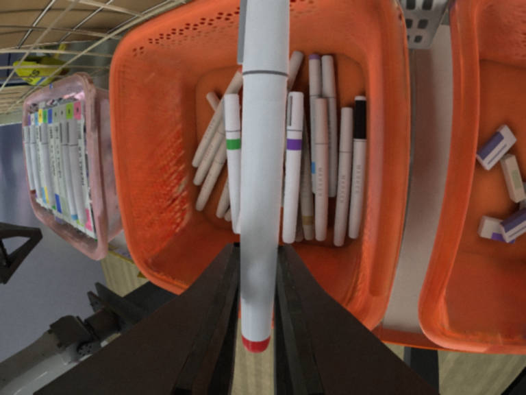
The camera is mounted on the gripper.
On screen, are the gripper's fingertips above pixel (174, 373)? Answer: Yes
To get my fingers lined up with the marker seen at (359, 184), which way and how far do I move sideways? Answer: Right: 8.2 cm
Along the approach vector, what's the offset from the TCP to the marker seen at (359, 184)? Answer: 12.6 cm
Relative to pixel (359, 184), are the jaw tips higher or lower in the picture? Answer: Lower
